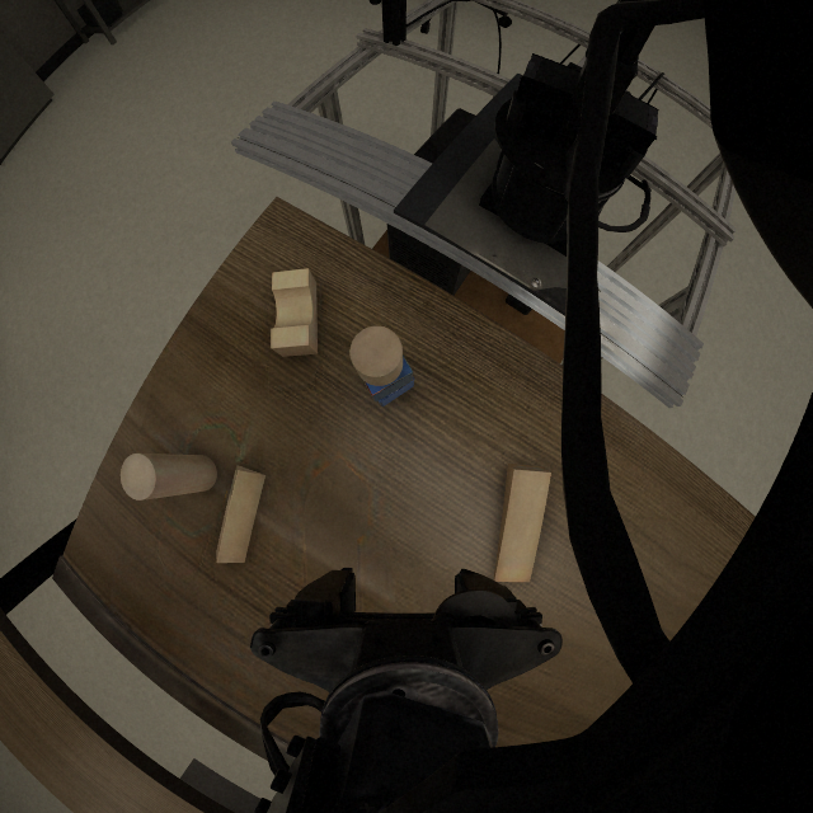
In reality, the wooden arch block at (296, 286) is 1.2 inches wide.
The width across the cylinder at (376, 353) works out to 1.1 inches.
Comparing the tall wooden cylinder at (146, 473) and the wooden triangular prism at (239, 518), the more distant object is the wooden triangular prism.
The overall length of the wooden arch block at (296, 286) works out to 2.5 inches.
